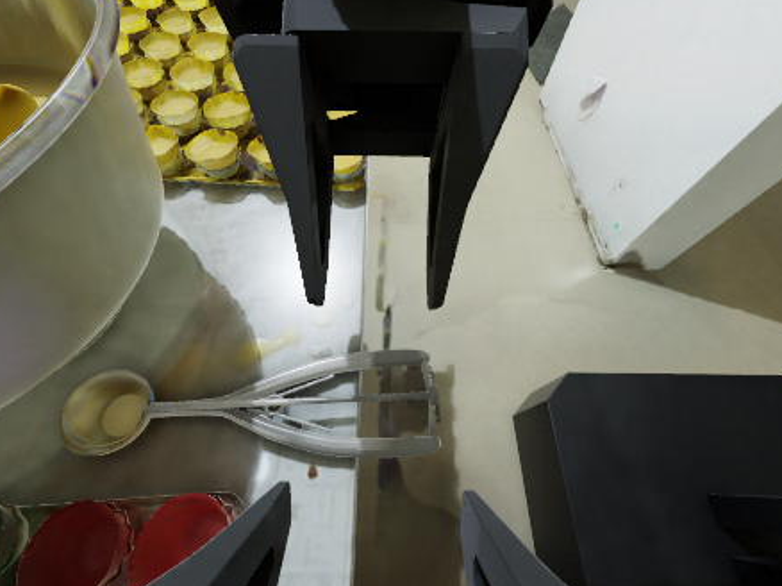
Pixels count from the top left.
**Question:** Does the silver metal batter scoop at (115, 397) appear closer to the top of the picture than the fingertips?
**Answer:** Yes.

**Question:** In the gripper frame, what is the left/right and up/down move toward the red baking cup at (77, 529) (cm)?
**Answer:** You'd go 14.7 cm left and 7.0 cm down.

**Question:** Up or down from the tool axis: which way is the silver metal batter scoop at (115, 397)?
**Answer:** Move down.

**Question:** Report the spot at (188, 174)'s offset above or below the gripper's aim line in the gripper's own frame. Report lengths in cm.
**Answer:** It's 10.8 cm up.

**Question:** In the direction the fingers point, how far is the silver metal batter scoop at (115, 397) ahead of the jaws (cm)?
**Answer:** 9.8 cm along the approach axis.

